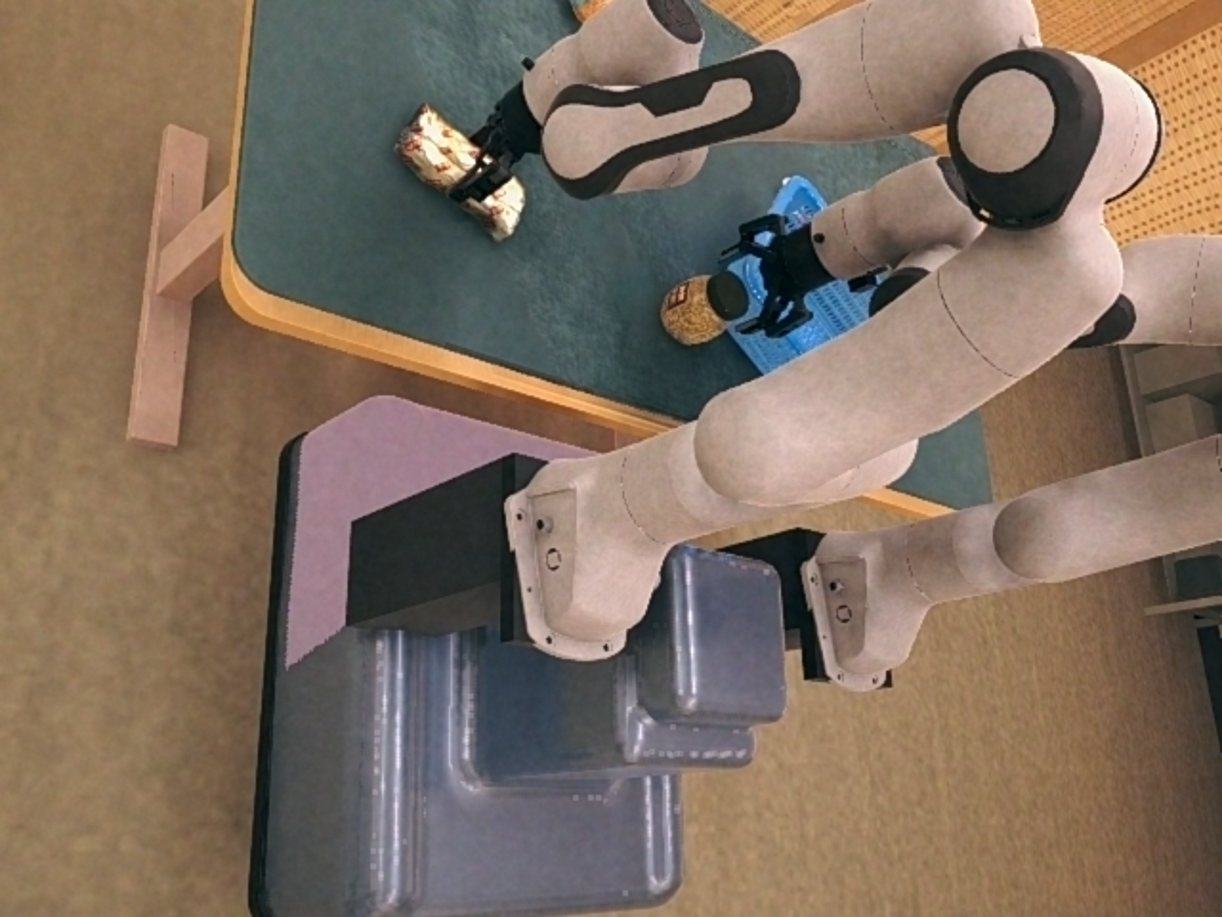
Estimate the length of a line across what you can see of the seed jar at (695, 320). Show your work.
Real size ≈ 8.3 cm
Endpoints: (680, 282), (704, 341)
Size in pixels = √((704 − 680)² + (341 − 282)²) = 64 px
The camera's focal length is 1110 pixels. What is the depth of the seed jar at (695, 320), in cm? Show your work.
Distance from the camera = focal length × real size ÷ size in pixels = 1110 × 8.3 ÷ 64 = 144.0 cm
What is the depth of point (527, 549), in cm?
116.8
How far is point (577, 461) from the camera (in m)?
1.19
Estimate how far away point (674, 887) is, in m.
1.68
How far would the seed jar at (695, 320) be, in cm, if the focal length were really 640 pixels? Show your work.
Distance from the camera = focal length × real size ÷ size in pixels = 640 × 8.3 ÷ 64 = 83.0 cm
